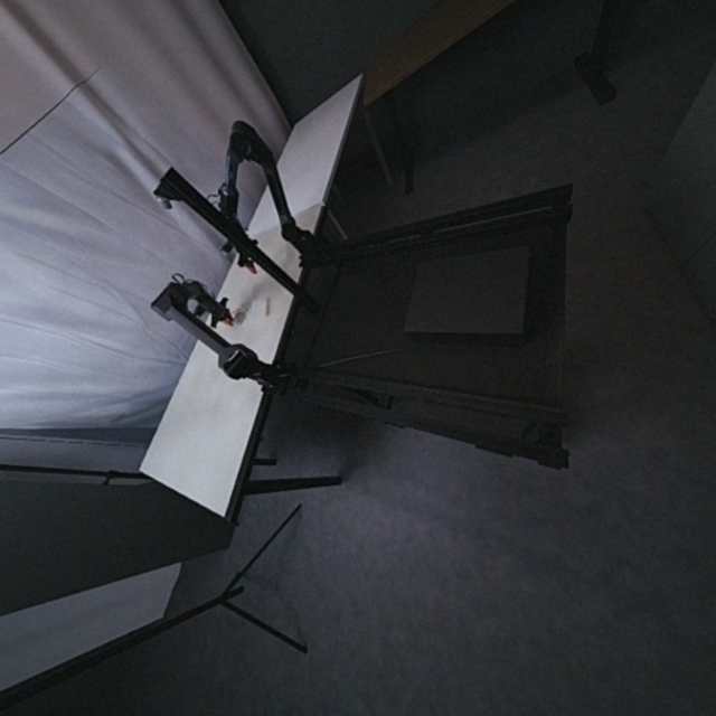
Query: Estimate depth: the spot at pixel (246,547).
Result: Close to 1.48m.
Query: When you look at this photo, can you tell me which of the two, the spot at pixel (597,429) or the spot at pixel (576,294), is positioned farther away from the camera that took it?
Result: The spot at pixel (576,294), it's more distant.
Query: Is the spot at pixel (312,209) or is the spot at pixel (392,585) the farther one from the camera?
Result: the spot at pixel (312,209)
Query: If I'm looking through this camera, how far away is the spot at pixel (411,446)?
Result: It's about 1.24m away.
